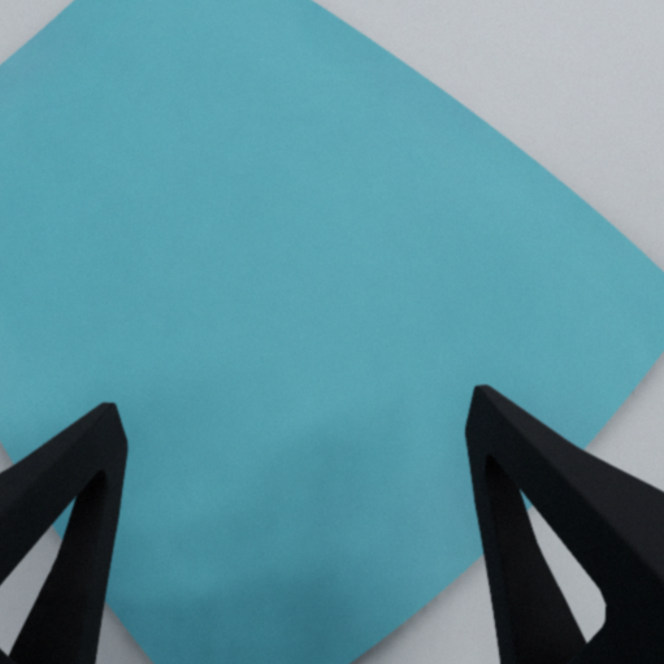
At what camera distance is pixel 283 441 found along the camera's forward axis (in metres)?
0.171

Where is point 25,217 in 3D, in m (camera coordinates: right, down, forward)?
(-0.126, -0.045, 0.198)

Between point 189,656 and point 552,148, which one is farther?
point 552,148

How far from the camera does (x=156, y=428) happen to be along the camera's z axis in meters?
0.176

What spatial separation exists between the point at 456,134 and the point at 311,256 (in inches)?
2.77

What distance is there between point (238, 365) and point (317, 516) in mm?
55

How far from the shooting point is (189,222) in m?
0.191

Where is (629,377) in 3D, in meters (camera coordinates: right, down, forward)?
(0.096, 0.016, 0.160)

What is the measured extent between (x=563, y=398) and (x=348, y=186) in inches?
4.00

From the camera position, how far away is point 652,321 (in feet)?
0.533

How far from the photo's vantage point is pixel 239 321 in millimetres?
181

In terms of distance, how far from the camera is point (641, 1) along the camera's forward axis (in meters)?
0.196

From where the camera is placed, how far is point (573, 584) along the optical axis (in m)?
0.151

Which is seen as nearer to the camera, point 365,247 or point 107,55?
point 365,247

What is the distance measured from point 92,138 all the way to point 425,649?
22.7 centimetres

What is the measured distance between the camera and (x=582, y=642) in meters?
0.085

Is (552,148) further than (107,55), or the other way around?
(107,55)

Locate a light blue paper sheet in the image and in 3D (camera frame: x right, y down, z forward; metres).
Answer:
(274, 303), at (-0.019, -0.009, 0.182)
